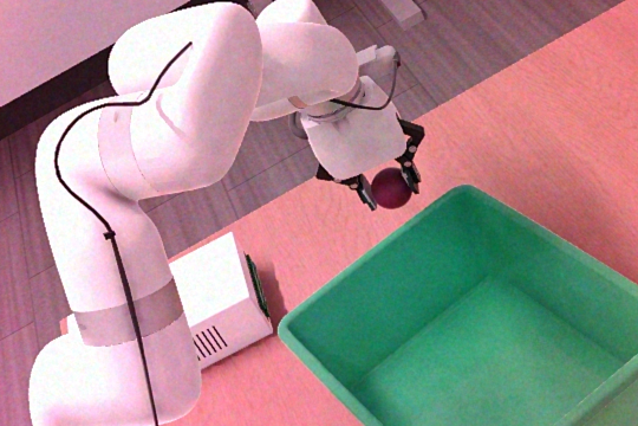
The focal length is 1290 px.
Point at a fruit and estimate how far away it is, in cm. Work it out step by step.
Position in the image: (391, 186)
Opposite edges: (380, 171), (399, 208)
Size in the image = √((399 - 380)² + (208 - 171)²) = 42 px
True size ≈ 5.2 cm
Distance from the camera = focal length × true size / size in the image = 1290 × 5.2 / 42 = 159.7 cm
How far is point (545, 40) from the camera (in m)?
3.413
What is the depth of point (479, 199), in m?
1.532
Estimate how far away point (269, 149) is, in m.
3.571
